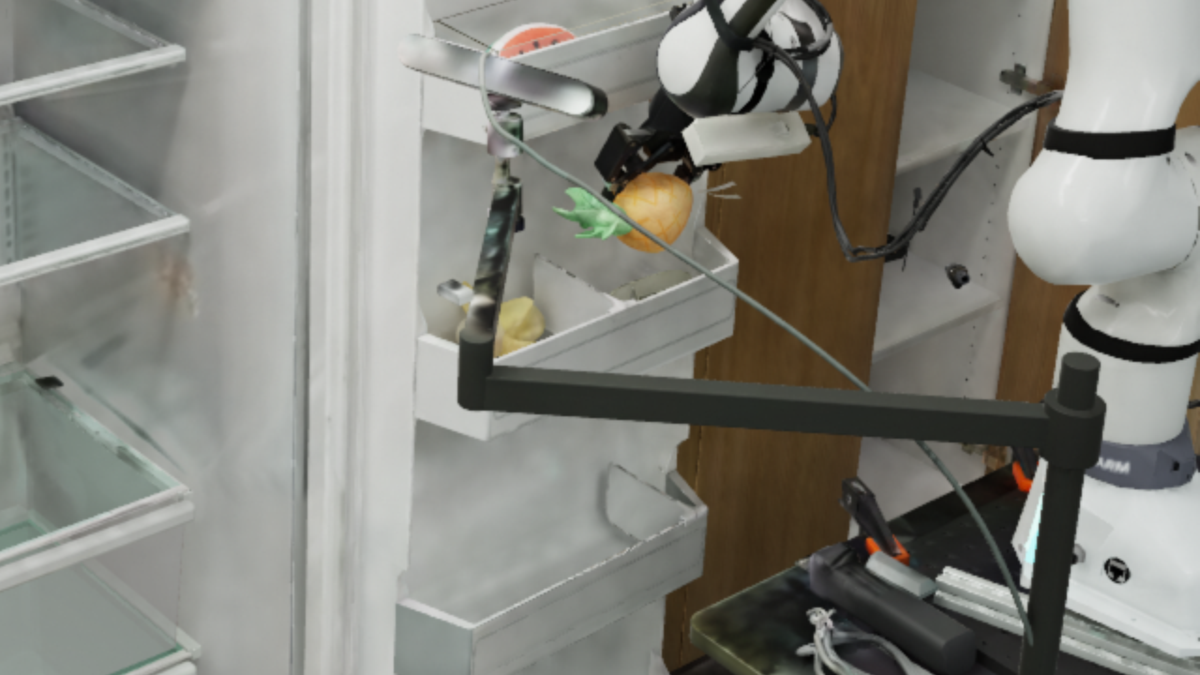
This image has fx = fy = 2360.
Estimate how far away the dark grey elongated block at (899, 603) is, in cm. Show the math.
Actual size ~ 16.2 cm
Endpoints: (816, 551), (976, 652)
Size in pixels = sqrt((976 - 816)**2 + (652 - 551)**2) = 189 px
Depth = focal length * actual size / size in pixels = 2360 * 16.2 / 189 = 202.3 cm
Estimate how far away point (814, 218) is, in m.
3.315
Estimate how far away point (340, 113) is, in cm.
241.3
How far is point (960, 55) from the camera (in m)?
3.739
